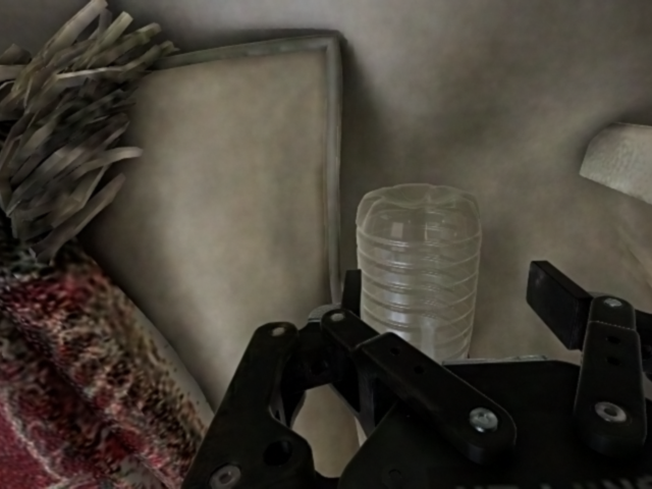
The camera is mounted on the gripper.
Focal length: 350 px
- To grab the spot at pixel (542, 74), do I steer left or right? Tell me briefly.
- Pretty sure it's right.
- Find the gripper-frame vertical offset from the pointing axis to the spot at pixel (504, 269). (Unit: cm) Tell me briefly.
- The gripper should go 2.8 cm down.
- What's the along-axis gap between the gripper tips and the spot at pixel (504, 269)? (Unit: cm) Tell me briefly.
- 6.8 cm.
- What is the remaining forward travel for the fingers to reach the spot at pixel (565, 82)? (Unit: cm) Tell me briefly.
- 1.5 cm.
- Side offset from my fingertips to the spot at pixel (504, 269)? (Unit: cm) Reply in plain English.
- 6.1 cm right to line up with the spot at pixel (504, 269).
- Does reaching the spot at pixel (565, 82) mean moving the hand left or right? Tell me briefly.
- Right.
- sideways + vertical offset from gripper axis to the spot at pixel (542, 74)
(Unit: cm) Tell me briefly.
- It's 4.1 cm right and 8.9 cm up.
